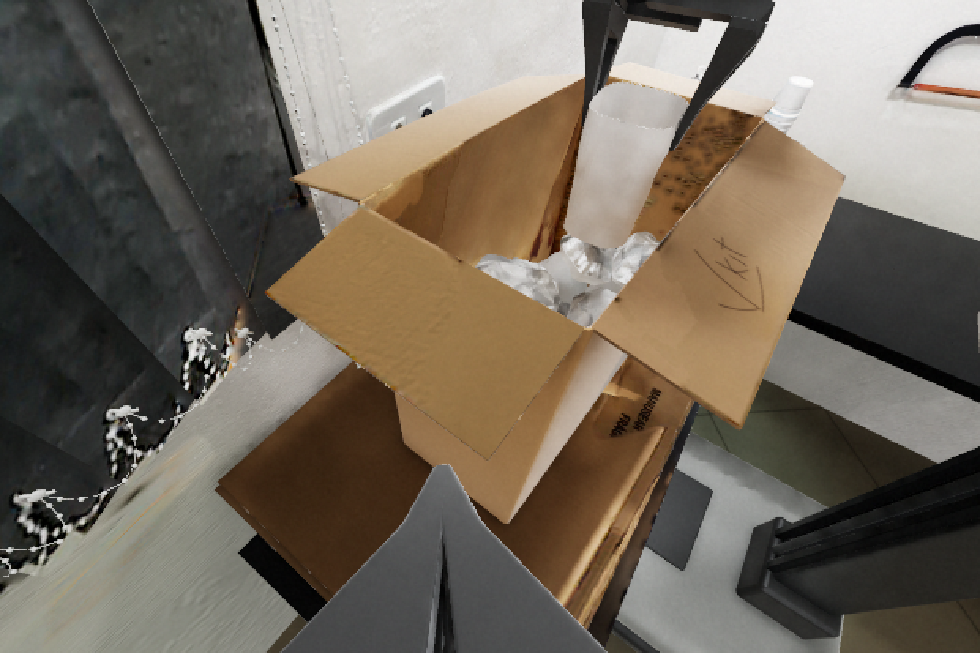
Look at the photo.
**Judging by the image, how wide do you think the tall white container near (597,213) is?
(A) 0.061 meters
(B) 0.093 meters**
A

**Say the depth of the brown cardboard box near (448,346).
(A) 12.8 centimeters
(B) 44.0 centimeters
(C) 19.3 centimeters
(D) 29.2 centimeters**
C

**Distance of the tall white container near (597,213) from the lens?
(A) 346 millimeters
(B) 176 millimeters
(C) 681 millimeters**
A

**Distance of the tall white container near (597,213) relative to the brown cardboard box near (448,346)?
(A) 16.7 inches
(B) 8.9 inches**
B

